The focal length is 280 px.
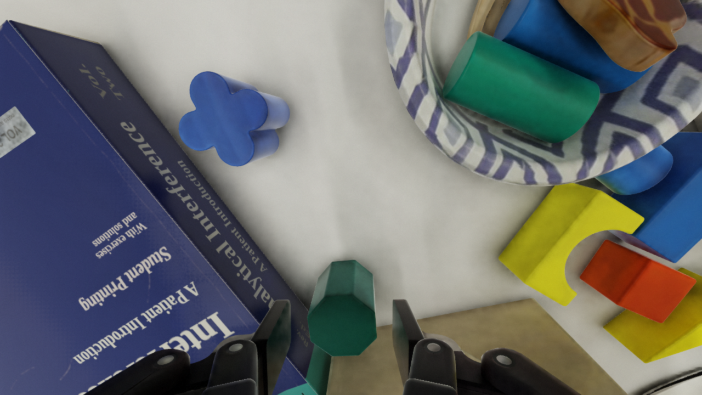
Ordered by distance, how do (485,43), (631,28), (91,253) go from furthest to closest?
(91,253) > (485,43) > (631,28)

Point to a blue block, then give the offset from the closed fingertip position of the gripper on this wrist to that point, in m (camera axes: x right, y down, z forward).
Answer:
(222, 123), offset (-0.053, -0.090, -0.008)

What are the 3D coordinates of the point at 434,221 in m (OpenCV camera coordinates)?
(0.053, 0.015, 0.177)

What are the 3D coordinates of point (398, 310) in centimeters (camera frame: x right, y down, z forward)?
(2.0, 4.7, 11.8)

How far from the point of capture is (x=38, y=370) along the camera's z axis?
164mm

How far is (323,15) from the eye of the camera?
150mm

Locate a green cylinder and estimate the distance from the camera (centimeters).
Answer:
(532, 107), 12.4 centimeters

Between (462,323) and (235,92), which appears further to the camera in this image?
(462,323)

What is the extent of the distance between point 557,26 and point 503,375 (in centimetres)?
13.3

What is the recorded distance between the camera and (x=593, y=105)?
12.1 centimetres

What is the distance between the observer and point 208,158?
0.17 m

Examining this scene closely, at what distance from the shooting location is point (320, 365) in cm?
17.6

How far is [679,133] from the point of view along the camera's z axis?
0.496 feet

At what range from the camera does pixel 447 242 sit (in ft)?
0.59

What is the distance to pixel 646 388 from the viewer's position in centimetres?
20.3

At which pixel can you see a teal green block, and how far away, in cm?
(349, 303), 14.9 cm

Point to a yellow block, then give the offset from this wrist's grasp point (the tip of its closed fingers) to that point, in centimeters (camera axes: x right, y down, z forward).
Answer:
[572,217], offset (11.9, -4.7, 1.0)

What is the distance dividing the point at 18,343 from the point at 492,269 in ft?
0.94

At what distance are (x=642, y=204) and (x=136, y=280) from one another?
269mm

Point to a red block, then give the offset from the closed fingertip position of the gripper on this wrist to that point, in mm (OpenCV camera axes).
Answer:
(660, 294), offset (171, -5, 16)

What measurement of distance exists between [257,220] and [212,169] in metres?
0.04

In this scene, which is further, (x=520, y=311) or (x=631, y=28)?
(x=520, y=311)
